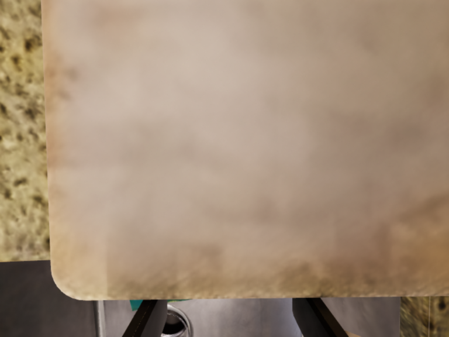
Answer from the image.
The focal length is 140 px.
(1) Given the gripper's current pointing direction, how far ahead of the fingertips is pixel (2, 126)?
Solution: About 0.8 centimetres.
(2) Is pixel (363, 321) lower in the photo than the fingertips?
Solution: Yes.
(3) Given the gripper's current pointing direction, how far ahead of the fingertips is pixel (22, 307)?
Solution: About 7.5 centimetres.
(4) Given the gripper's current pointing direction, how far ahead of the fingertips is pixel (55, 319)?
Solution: About 10.3 centimetres.
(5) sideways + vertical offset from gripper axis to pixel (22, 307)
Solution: 24.6 centimetres to the left, then 9.3 centimetres down.
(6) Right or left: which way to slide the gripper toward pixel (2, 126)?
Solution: Left.
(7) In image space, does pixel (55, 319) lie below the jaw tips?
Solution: Yes.
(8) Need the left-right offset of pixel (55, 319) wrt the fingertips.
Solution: 24.3 centimetres to the left.
